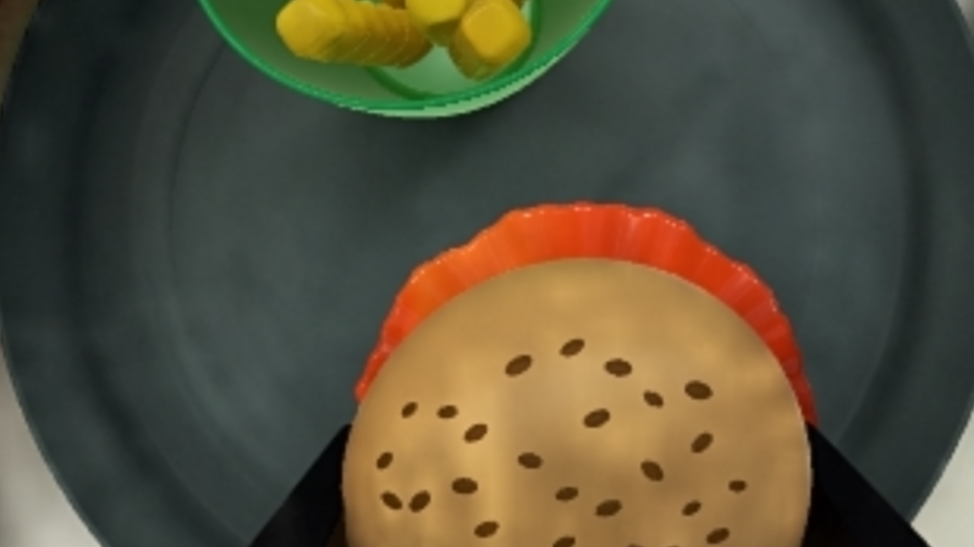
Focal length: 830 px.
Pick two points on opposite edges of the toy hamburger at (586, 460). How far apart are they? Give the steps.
Real size: about 6.0 cm
Endpoints: (348, 441), (810, 478)
Size in the image = sqrt((810 - 348)^2 + (478 - 441)^2) = 463 px
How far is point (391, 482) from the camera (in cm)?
10.4
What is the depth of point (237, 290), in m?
0.21
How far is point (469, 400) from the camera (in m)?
0.10
